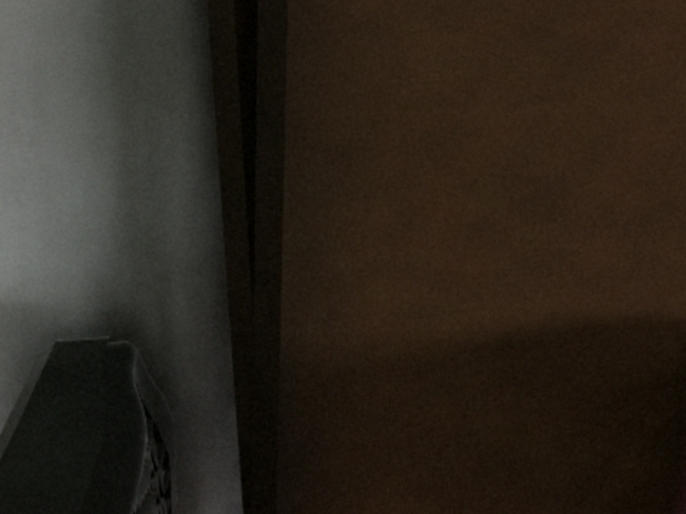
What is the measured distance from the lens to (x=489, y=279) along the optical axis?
3.39 inches

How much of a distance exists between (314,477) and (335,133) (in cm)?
2.1

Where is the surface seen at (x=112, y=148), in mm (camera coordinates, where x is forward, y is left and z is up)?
(89, 12, 6)

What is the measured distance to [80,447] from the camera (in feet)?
0.264

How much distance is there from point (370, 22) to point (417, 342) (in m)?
0.019

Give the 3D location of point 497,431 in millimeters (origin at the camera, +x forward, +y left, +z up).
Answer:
(92, -8, -9)

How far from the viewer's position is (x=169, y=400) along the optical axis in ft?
0.324

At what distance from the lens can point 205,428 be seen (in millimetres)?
100

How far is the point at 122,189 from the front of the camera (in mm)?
91

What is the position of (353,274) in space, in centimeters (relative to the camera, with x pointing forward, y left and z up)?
(8.5, -0.1, -0.1)

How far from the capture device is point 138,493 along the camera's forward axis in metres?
0.081

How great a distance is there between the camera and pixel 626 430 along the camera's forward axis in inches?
3.66

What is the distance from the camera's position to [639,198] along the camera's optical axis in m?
0.084

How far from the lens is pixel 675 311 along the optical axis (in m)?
0.089
